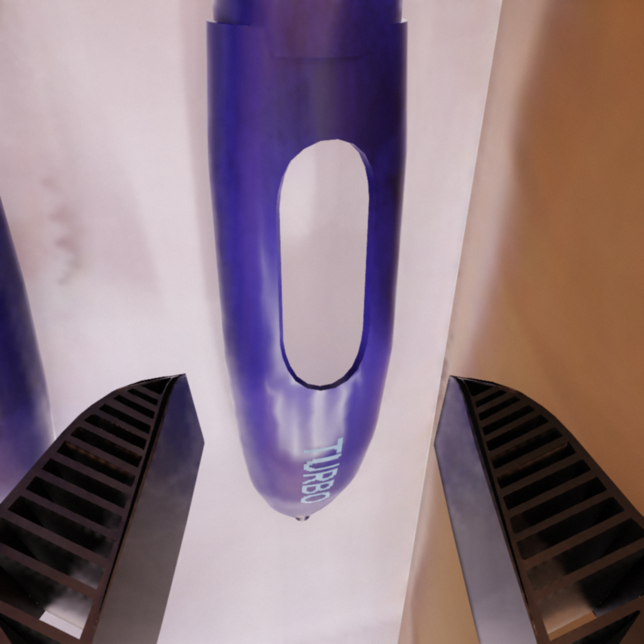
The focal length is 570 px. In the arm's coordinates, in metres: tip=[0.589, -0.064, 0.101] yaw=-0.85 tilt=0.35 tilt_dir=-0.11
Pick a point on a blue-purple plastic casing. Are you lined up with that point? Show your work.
Blue-purple plastic casing: pixel (280, 80)
Spot straight below the gripper: (287, 314)
Offset right in the picture ≈ -0.004 m
Offset up in the picture ≈ 0.057 m
Picture right, in the arm's axes = (cos(yaw), sin(yaw)) = (cos(-0.85), sin(-0.85)) = (0.660, -0.751)
Picture up, in the arm's axes = (-sin(yaw), cos(yaw)) = (0.751, 0.660)
Move = offset right · picture right + offset up · picture up = -0.004 · (0.660, -0.751) + 0.057 · (0.751, 0.660) = (0.040, 0.041) m
Target = tip + move = (0.589, -0.064) + (0.040, 0.041) = (0.629, -0.023) m
Distance to move = √(0.040² + 0.041²) = 0.057 m
Lined up (within 0.02 m)? 0.057 ≥ 0.02, so no
